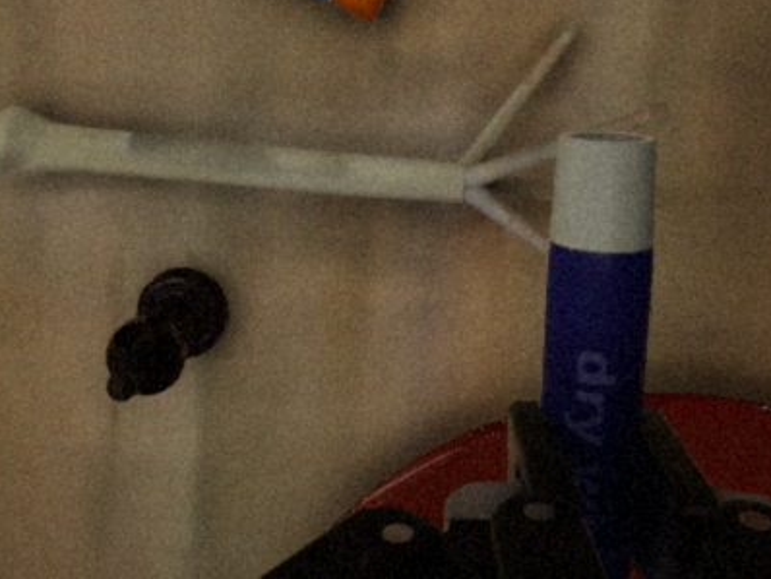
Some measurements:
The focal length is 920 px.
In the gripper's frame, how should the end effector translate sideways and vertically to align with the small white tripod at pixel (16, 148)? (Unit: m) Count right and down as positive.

-0.145, -0.039

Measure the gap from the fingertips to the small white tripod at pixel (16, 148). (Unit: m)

0.184

